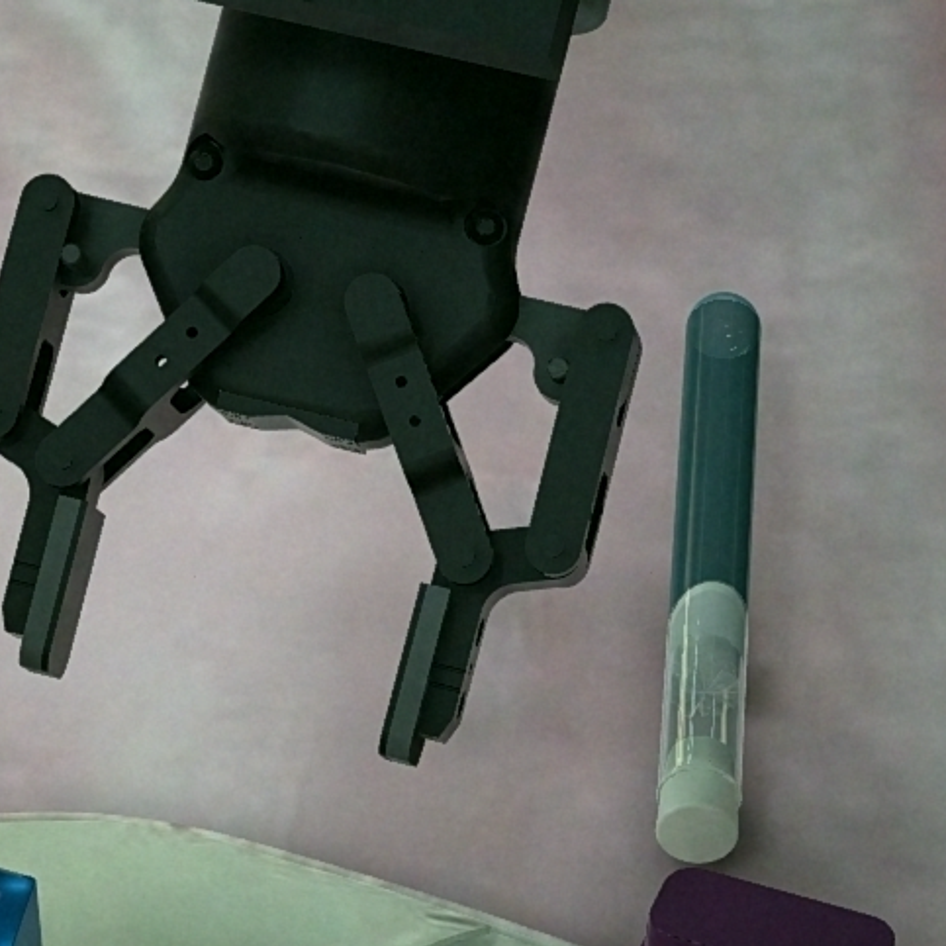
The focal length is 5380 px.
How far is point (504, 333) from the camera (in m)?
1.151
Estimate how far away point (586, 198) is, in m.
1.514
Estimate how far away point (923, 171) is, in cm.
152.4
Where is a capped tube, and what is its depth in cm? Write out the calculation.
Position in the image: (698, 670)
Edges: (671, 547), (752, 550)
Apparent span = √((752 − 671)² + (550 − 547)²) = 81 px
Actual span ≈ 2.0 cm
Depth = focal length × actual span ÷ apparent span = 5380 × 2.0 ÷ 81 = 132.8 cm
